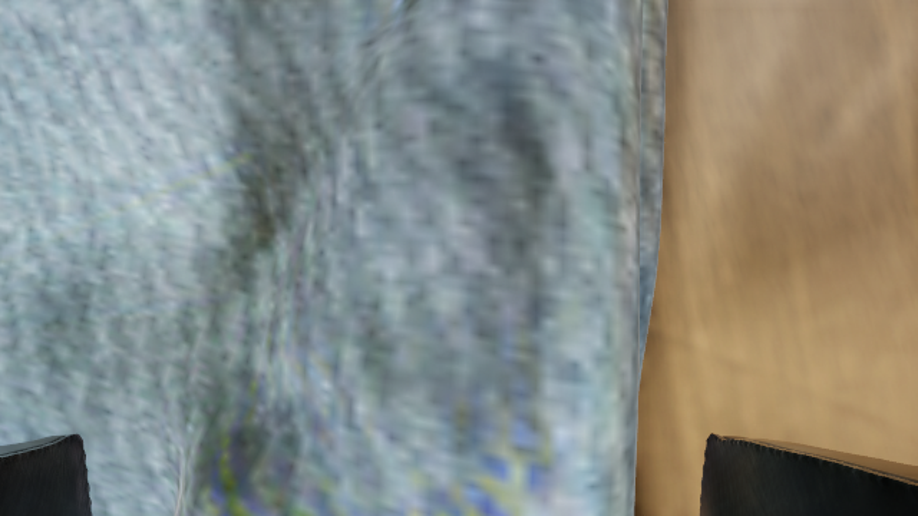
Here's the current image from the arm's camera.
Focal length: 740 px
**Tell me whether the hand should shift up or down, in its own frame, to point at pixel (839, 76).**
You'd move up.

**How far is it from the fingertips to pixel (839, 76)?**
It measures 8.5 cm.

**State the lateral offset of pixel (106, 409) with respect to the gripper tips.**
Maybe 4.9 cm to the left.

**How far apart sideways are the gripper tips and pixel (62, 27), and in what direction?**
Something like 5.7 cm to the left.

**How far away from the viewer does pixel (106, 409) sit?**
Estimated at 11.9 cm.

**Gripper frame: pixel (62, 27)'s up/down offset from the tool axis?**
Target offset 5.6 cm up.

